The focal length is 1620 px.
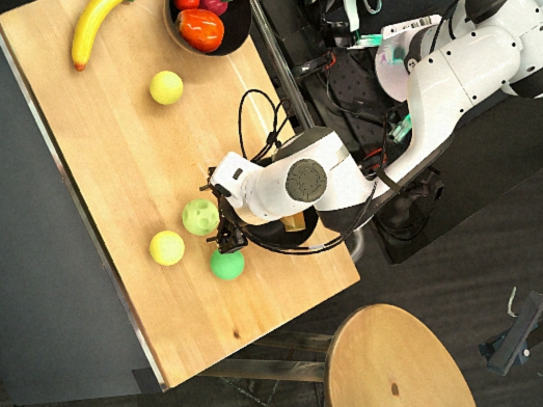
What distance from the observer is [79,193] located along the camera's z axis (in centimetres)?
279.0

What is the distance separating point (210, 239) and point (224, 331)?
0.596ft

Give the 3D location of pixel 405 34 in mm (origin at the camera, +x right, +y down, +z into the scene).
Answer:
(265, -334, 3219)

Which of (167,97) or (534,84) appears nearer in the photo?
(534,84)

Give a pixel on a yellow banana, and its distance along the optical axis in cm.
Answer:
(90, 12), 280.6 cm

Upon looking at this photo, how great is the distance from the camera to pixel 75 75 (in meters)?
2.81

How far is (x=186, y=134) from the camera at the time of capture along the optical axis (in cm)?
290.9

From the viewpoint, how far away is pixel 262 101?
118.11 inches

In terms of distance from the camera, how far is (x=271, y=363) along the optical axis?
3.38 meters

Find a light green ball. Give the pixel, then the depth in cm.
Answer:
[194, 217], 283.0 cm

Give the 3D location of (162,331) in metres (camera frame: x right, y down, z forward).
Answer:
(-0.190, 0.223, 2.828)

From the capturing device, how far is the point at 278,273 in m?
2.96

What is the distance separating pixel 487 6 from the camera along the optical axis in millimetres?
2629

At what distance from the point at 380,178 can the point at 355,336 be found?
1.905 ft

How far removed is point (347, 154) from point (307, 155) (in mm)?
92

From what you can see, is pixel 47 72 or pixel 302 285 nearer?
pixel 47 72

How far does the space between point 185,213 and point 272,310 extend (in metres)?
0.25

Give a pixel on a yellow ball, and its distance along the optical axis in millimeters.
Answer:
(162, 247), 2793 millimeters

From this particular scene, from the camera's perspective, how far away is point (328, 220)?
104.18 inches

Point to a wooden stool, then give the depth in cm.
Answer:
(358,368), 314.9 cm
